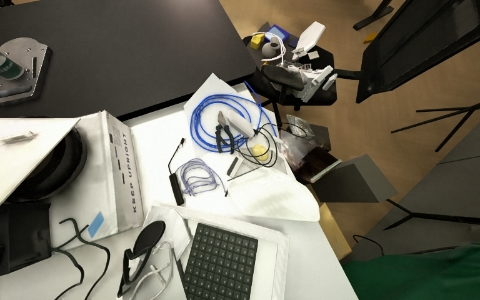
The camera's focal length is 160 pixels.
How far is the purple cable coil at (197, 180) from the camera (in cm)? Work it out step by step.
Real span ≈ 10.6 cm
Edge pixels: (184, 186), (216, 172)
Span in the image = √((216 − 184)² + (186 − 172)²) = 35 px
Depth = focal length × real span ÷ span in the image = 160 × 10.6 ÷ 35 = 48.5 cm
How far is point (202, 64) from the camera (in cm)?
62.5
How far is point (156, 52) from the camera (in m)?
0.63
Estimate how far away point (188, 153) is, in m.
0.54
